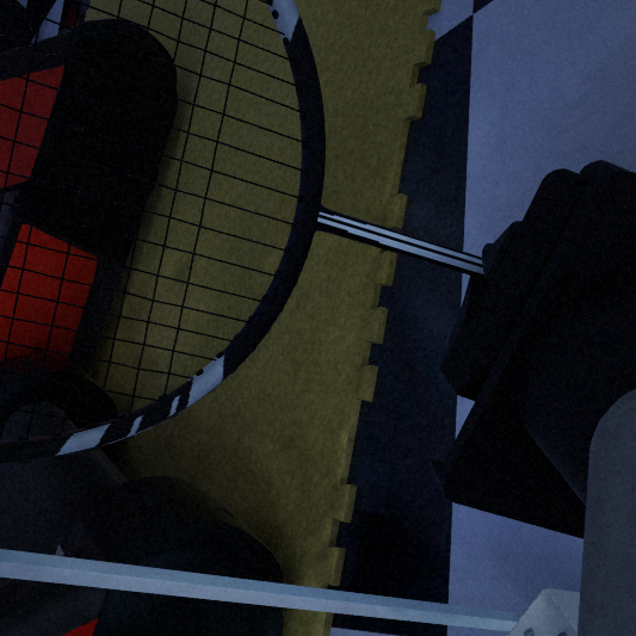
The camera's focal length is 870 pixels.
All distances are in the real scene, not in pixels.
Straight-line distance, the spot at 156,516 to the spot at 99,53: 116 centimetres.
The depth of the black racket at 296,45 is 28 centimetres.
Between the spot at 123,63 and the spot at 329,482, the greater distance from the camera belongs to the spot at 123,63.
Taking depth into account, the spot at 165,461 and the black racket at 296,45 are 141 centimetres apart.
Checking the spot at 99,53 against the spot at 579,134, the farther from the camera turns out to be the spot at 99,53.
